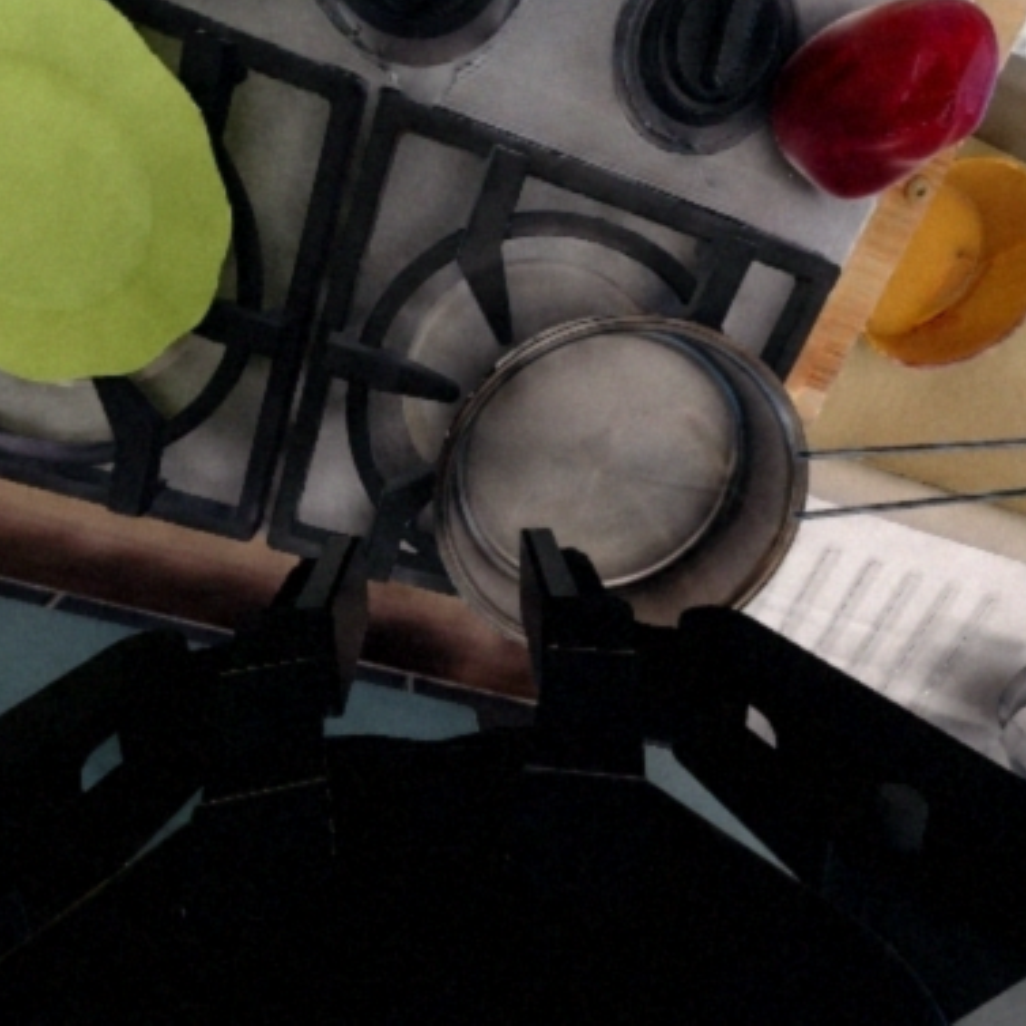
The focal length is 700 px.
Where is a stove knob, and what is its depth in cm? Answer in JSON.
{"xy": [714, 50], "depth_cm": 16.5}
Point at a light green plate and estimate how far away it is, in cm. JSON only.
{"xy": [53, 200], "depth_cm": 16.4}
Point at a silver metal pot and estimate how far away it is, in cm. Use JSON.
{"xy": [692, 412], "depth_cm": 20.1}
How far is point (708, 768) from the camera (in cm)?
10.7
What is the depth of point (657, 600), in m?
0.213
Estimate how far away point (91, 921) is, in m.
0.062
